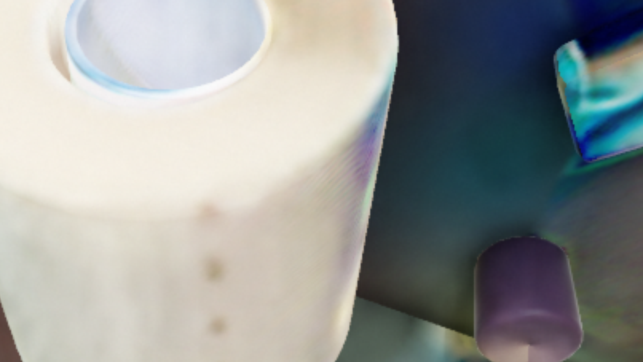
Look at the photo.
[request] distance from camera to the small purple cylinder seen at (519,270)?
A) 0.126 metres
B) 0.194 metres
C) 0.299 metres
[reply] B
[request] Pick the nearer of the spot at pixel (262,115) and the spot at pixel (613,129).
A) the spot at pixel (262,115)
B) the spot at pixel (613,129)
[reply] A
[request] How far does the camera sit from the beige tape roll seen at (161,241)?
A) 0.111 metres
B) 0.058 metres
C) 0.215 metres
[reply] A
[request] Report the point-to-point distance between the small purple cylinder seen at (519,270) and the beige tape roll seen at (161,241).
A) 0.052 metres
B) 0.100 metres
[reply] B
